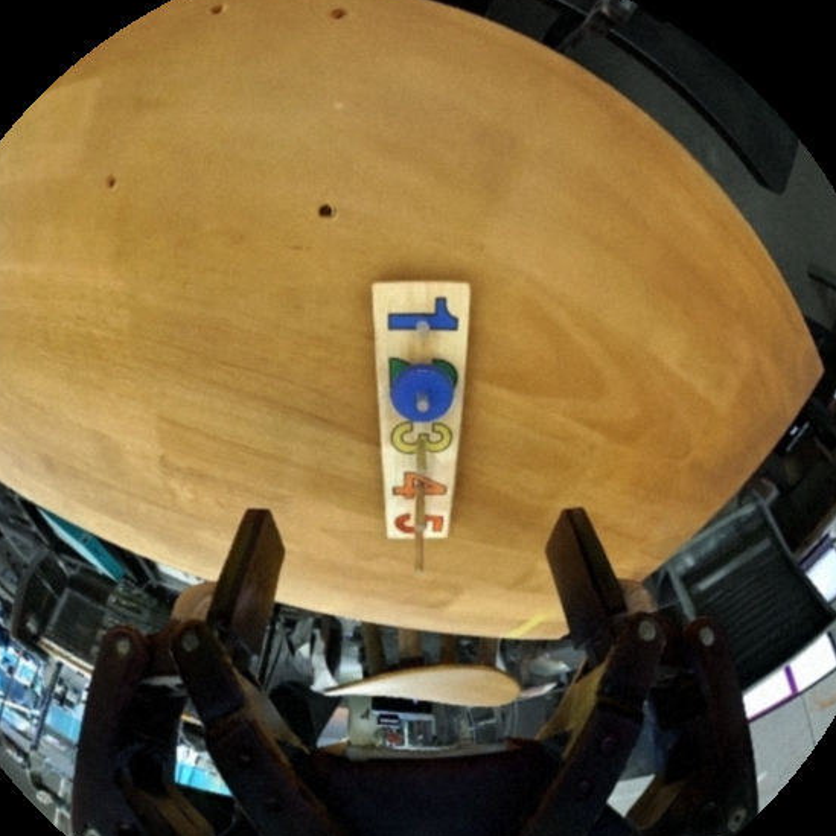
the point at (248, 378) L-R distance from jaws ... left: 109 mm
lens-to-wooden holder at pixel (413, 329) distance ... 190 mm
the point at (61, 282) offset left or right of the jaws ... left: 271 mm
